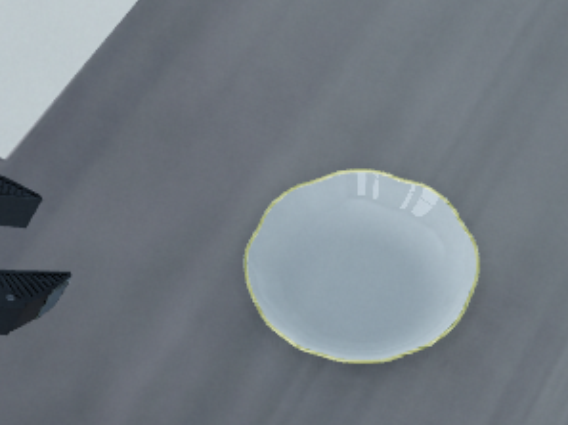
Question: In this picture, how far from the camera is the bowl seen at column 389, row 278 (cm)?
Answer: Roughly 90.7 cm.

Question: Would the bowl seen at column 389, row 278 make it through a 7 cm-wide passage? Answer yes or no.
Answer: No.

